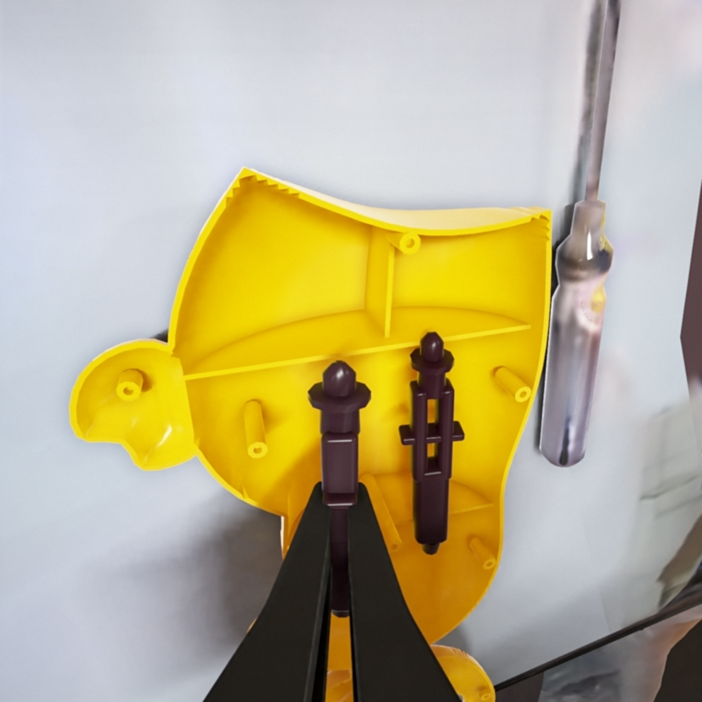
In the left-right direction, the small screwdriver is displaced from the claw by 65 millimeters right.
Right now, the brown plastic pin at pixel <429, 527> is 36 millimeters from the gripper tips.
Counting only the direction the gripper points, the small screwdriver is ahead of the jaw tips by 47 millimeters.
